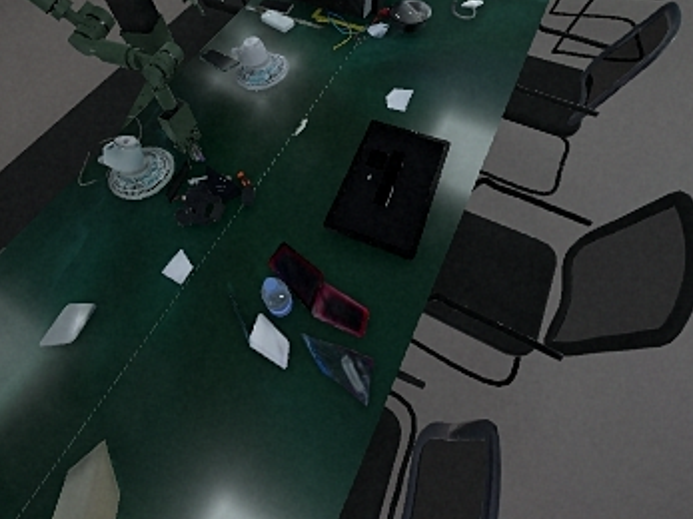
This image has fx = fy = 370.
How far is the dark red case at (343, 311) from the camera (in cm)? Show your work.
Actual size ≈ 15.5 cm
Edge pixels: (315, 297), (367, 323)
Apparent size = √((367 − 315)² + (323 − 297)²) = 58 px
Depth = focal length × actual size / apparent size = 370 × 15.5 / 58 = 98.9 cm
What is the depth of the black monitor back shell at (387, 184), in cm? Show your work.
Actual size ≈ 24.6 cm
Edge pixels: (353, 173), (427, 197)
Apparent size = √((427 − 353)² + (197 − 173)²) = 78 px
Depth = focal length × actual size / apparent size = 370 × 24.6 / 78 = 116.7 cm
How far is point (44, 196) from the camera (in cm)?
220.3
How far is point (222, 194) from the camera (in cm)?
118.9
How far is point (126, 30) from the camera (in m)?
1.499
